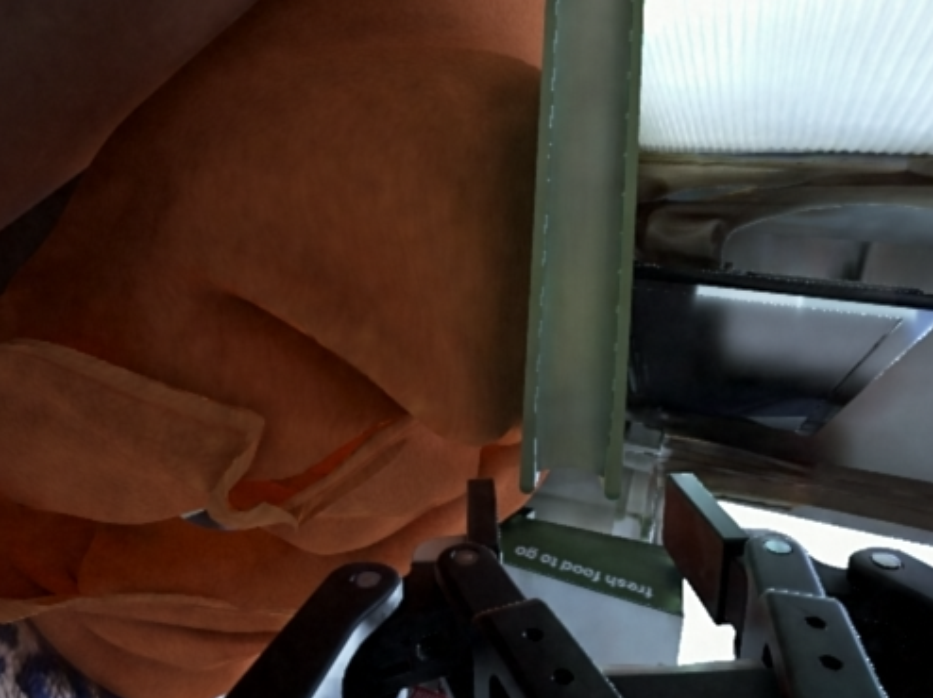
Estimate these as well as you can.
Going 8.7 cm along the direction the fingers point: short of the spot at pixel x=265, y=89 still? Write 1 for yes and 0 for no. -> 0
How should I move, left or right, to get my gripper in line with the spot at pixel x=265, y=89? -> Confirmed: left.
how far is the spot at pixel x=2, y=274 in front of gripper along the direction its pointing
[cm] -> Roughly 24 cm ahead of the tips.
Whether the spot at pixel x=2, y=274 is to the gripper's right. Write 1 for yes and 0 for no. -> 0
